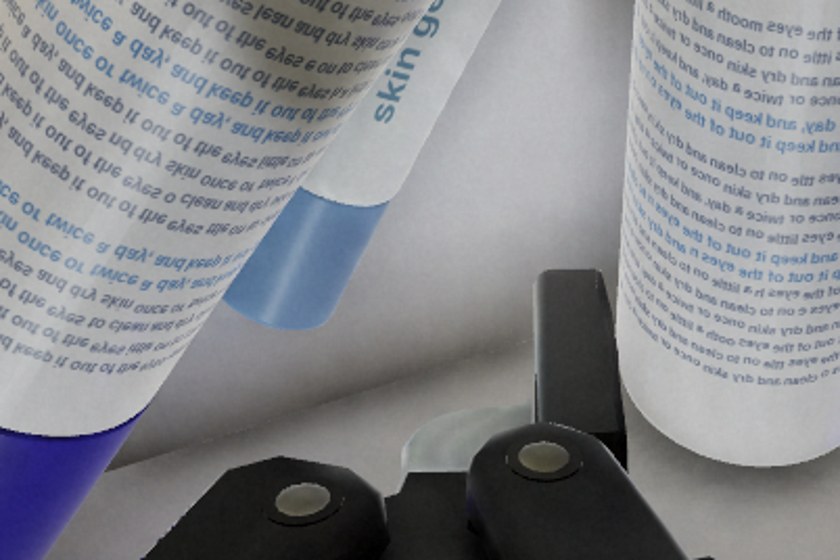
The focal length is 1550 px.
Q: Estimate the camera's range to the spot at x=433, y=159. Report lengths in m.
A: 0.199m
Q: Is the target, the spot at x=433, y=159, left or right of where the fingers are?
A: Left
